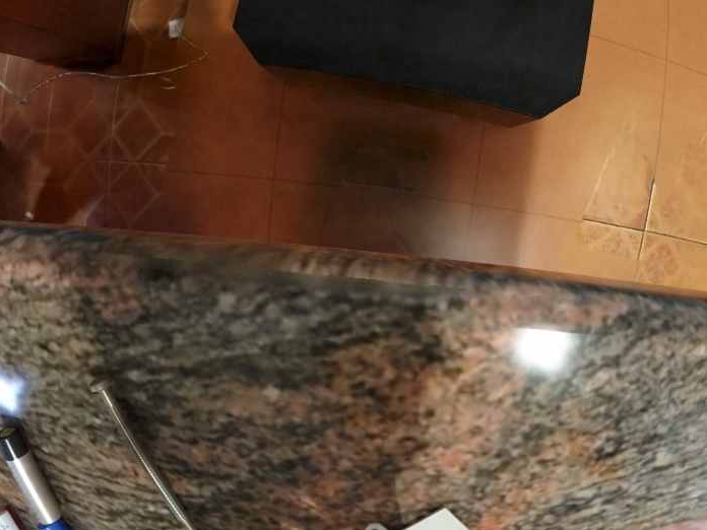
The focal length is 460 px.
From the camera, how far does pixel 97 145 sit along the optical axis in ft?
3.35

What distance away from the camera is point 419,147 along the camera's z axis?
3.180 feet

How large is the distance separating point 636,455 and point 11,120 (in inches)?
58.40

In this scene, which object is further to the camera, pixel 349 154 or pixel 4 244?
pixel 349 154

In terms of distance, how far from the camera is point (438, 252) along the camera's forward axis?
1.01 m

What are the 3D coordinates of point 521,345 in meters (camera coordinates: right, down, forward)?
(0.054, 0.026, 0.141)

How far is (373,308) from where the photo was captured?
14.3cm

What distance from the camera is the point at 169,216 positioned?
1.05 meters

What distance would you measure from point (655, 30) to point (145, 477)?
1255mm

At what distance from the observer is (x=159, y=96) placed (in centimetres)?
98.6

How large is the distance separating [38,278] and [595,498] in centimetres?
23.8

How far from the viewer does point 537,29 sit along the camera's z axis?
26.13 inches

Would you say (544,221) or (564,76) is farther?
(544,221)

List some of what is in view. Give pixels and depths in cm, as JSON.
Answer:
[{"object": "silver screwdriver", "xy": [137, 451], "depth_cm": 15.5}]

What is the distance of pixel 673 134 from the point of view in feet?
2.96

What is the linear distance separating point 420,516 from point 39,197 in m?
1.30

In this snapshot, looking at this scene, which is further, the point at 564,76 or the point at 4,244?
the point at 564,76

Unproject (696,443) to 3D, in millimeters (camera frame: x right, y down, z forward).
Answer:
(142, 75, 145)
